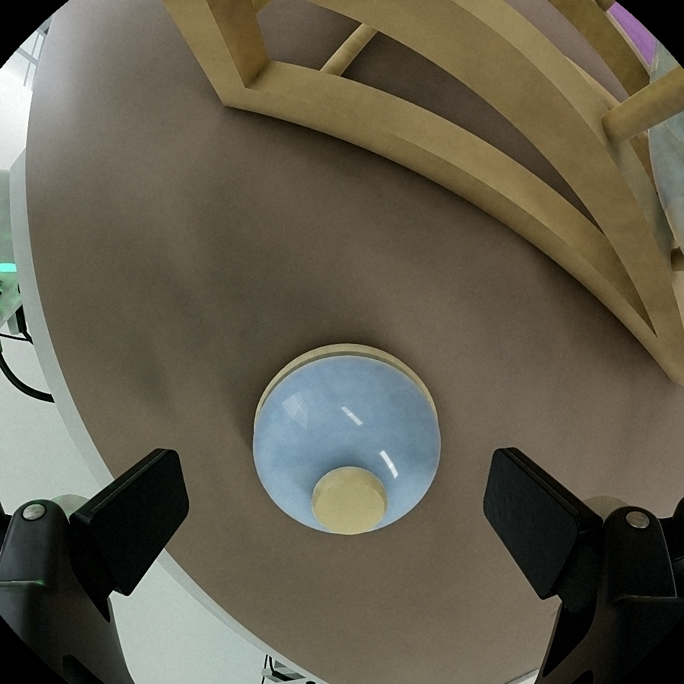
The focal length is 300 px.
Can you estimate how far pixel 479,634 is from the wooden plate rack seen at 511,61? Tell me briefly.

298 millimeters

Which of pixel 479,634 and the wooden plate rack seen at 511,61 is at the greater distance from the camera? Answer in a sentence.

Pixel 479,634 is farther.

Checking: how far is pixel 75,302 from pixel 397,523? Tell me briefly.

Just about 185 millimeters.

